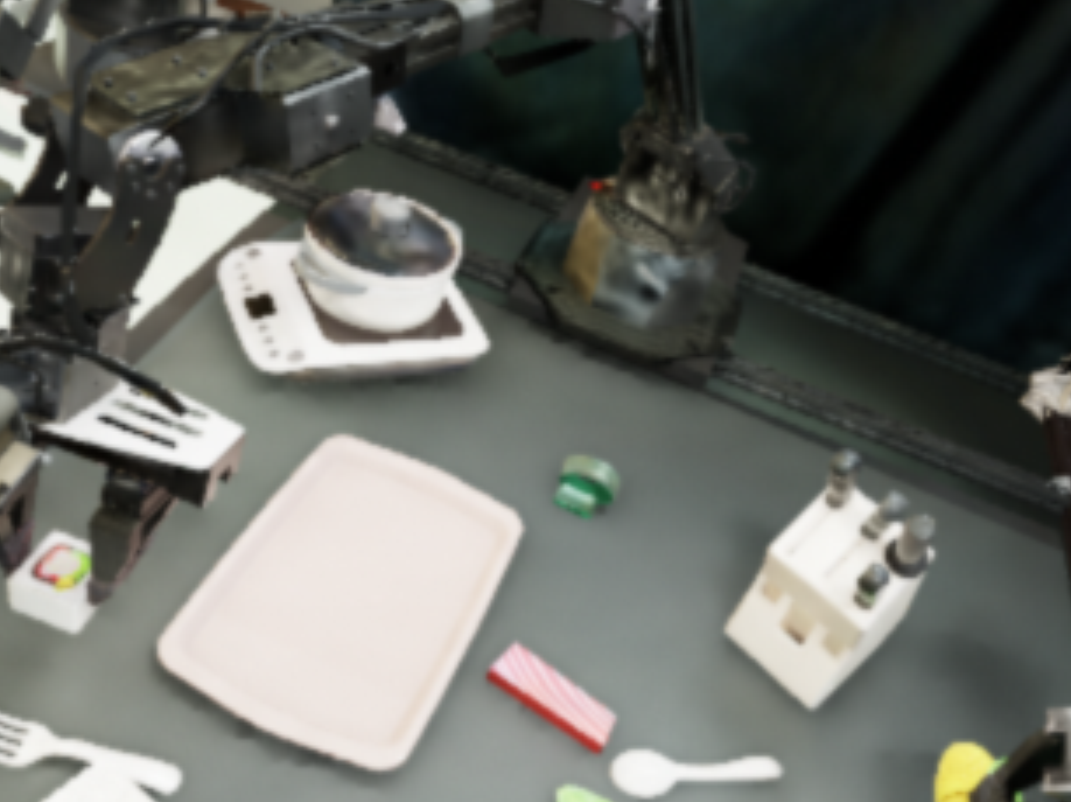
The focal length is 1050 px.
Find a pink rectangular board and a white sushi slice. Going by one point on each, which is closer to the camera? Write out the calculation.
Pink rectangular board: at (341, 621), depth ≈ 62.5 cm
White sushi slice: at (57, 569), depth ≈ 52.2 cm
Compare the depths: 52.2 < 62.5
Closer: white sushi slice
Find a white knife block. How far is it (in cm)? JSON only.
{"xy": [803, 628], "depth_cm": 67.6}
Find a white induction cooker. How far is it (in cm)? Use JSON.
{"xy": [264, 327], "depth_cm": 77.5}
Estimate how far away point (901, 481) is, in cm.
88.4
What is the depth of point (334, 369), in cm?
76.3
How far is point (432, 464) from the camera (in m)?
0.75
